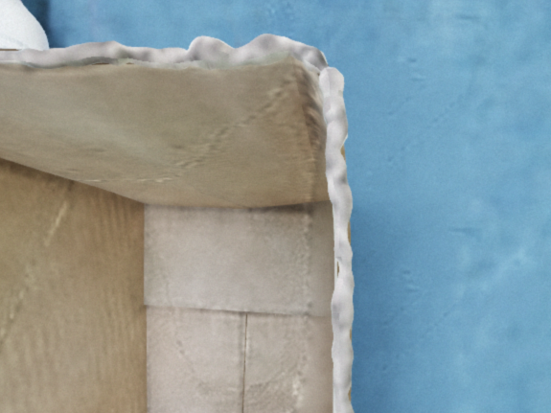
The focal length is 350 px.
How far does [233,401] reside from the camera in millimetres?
216

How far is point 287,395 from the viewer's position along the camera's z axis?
0.210m

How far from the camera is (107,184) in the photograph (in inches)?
7.72

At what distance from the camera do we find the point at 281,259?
0.729ft

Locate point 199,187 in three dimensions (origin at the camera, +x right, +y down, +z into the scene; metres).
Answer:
(-0.033, -0.007, 0.186)

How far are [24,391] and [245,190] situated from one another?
126mm

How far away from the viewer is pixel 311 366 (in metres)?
0.210

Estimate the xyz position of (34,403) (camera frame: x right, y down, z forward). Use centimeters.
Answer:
(-9.8, 8.5, 15.8)

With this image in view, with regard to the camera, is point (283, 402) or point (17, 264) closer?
point (17, 264)

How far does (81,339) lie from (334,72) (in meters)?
0.178

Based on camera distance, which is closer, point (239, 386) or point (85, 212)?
point (85, 212)

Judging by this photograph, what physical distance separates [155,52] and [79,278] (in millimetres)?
138

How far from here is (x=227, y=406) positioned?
217 millimetres

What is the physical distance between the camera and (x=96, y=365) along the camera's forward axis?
0.629ft

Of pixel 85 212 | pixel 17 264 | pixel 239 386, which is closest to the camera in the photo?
pixel 17 264

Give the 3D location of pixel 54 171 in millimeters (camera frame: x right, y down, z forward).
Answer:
(-88, -11, 172)

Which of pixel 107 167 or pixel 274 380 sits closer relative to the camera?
pixel 107 167

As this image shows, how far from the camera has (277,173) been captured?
0.534 ft

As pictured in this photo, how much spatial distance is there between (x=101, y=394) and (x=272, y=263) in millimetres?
114

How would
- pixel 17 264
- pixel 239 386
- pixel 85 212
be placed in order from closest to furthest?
pixel 17 264 < pixel 85 212 < pixel 239 386

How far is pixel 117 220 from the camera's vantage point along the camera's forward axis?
8.63 inches

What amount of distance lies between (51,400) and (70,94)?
0.139 meters

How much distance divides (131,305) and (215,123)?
150mm
